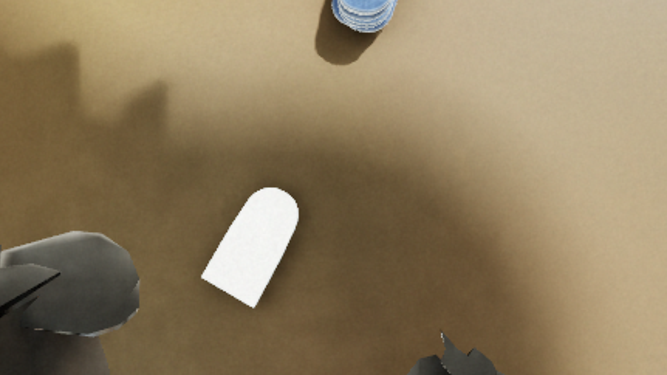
1. What distance separates the point at x=240, y=202 from the camera?
Looks like 185mm.
2. If I drew a straight line from the point at x=525, y=168 to the point at x=331, y=318, how long would it be?
Just about 77mm.
3. Depth of the point at x=0, y=73 from the viewer?
I'd say 191mm.
4. Estimate, in the real 3D scene, the distance from the point at x=126, y=17 to the point at x=240, y=202.
Looks like 81mm.
5. What's the z-distance of the point at x=126, y=17 from the camera?
Around 197mm.
